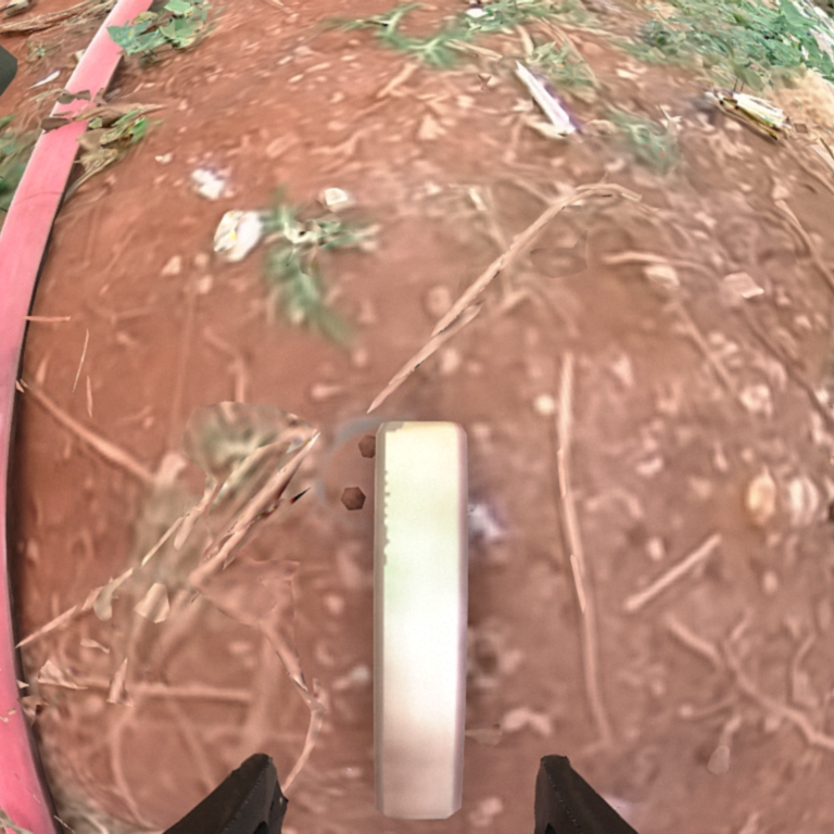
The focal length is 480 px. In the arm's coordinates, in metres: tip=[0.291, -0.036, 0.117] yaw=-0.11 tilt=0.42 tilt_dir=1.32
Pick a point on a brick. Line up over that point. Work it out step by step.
Brick: at (428, 779)
Where the gripper would land: (402, 735)
Error right in the picture: about 0.007 m
Error up in the picture: about -0.013 m
Picture right, in the arm's axes = (cos(yaw), sin(yaw)) = (cos(-0.11), sin(-0.11)) = (0.994, -0.110)
Picture up, in the arm's axes = (-sin(yaw), cos(yaw)) = (0.110, 0.994)
Move = error right * picture right + error up * picture up = 0.007 * (0.994, -0.110) + (-0.013) * (0.110, 0.994) = (0.006, -0.014) m
Target = tip + move = (0.291, -0.036) + (0.006, -0.014) = (0.297, -0.050) m
Length of the move = sqrt(0.006^2 + (-0.014)^2) = 0.015 m
Lined up before moving (within 0.02 m)? 0.015 < 0.02, so yes
